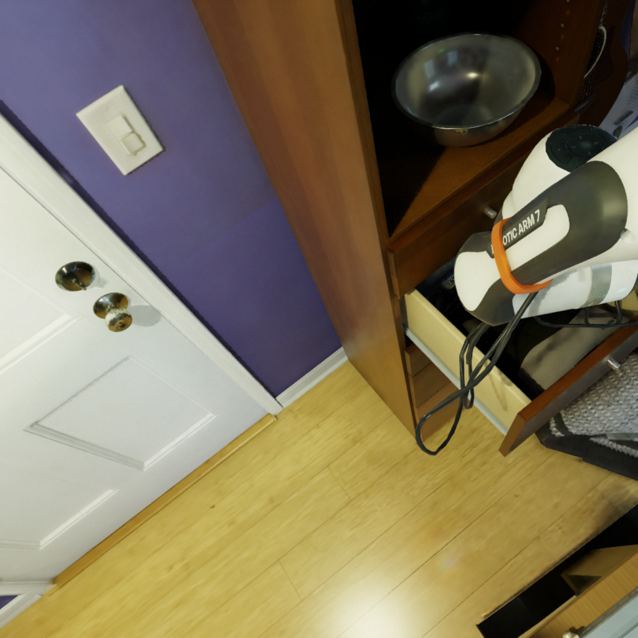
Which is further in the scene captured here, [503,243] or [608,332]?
[608,332]

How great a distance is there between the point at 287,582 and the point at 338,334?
792 mm

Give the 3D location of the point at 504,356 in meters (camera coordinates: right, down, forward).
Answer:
(0.308, 0.062, 0.800)

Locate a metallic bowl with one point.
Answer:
(473,87)

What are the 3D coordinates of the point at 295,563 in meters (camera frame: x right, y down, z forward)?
(-0.076, 0.772, 1.519)

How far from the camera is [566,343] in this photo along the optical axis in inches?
29.70

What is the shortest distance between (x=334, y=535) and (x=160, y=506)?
625 millimetres

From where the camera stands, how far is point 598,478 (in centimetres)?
143.7

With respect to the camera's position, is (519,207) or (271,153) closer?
(519,207)

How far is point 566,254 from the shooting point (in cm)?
34.5

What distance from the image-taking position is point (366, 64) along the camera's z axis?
2.745 ft

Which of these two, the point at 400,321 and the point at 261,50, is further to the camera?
the point at 400,321

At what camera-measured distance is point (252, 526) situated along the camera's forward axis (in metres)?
1.600

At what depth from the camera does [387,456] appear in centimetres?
160.5

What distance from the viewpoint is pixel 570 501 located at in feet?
4.678

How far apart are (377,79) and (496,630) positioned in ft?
4.298

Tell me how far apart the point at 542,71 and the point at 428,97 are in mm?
163

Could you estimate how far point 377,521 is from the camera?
152.0 centimetres
